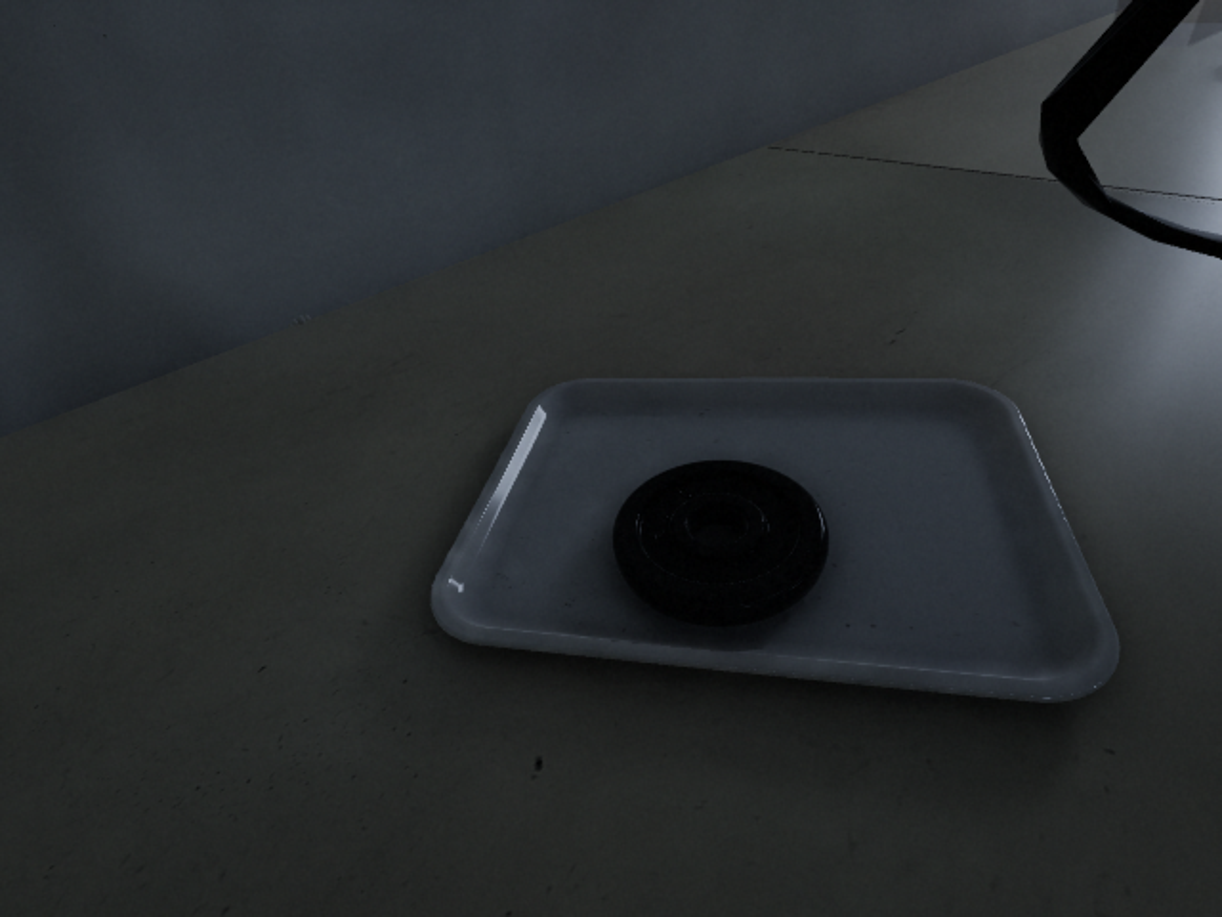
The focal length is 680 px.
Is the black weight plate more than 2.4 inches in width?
yes

